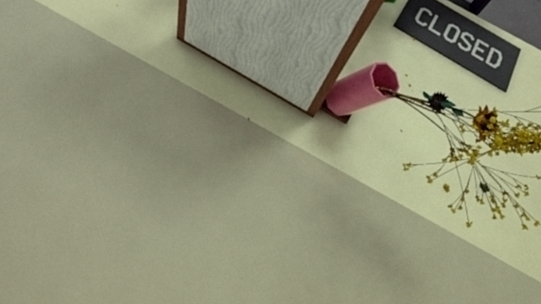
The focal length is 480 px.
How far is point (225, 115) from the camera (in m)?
0.622
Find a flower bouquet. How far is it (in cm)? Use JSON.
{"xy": [440, 102], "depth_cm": 50.3}
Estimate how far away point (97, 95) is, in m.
0.596
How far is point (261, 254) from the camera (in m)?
0.547
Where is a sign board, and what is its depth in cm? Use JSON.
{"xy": [495, 69], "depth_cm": 76.4}
